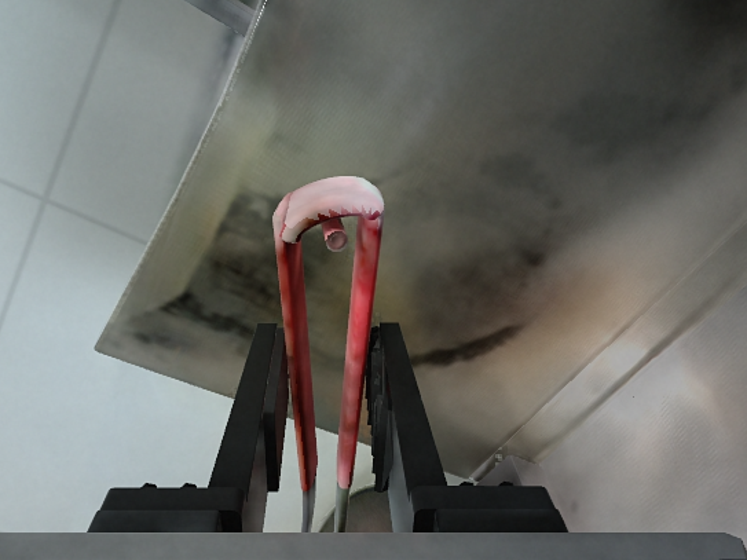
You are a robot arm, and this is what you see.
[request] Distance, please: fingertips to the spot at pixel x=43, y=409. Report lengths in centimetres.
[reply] 42.4 cm
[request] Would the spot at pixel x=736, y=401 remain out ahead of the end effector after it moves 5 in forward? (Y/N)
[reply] Y
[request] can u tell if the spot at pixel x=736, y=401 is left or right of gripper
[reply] Right
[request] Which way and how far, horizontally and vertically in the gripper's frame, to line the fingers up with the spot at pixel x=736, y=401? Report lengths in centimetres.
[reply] 28.2 cm right, 13.4 cm down
